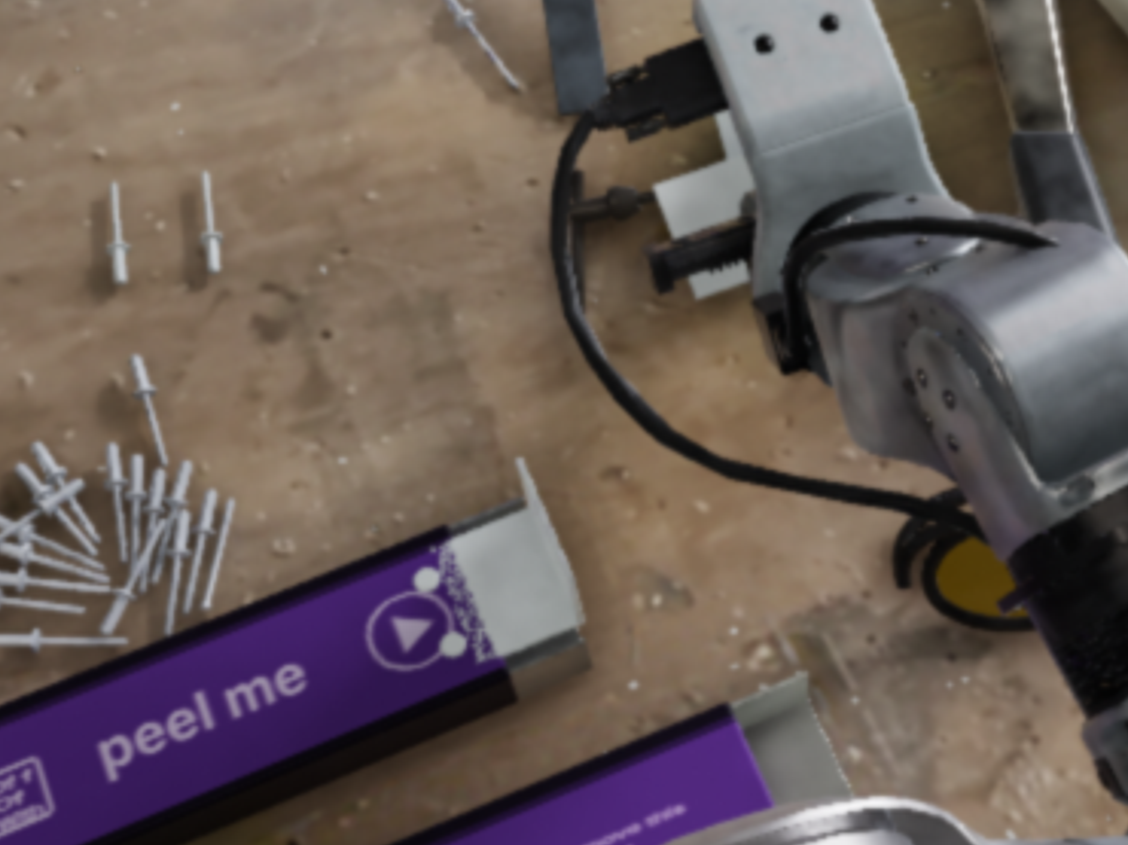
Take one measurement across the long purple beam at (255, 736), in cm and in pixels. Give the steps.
Physical size ~ 5.8 cm
Endpoints: (204, 622), (284, 802)
Size in the image = sqrt((284 - 204)**2 + (802 - 622)**2) = 197 px
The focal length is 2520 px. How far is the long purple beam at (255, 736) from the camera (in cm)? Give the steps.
Depth = focal length * physical size / size in the image = 2520 * 5.8 / 197 = 74.2 cm
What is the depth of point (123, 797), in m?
0.717
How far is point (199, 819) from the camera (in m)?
0.721
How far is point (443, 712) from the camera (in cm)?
73.6
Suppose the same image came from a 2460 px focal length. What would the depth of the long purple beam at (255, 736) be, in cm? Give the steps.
Depth = focal length * physical size / size in the image = 2460 * 5.8 / 197 = 72.4 cm
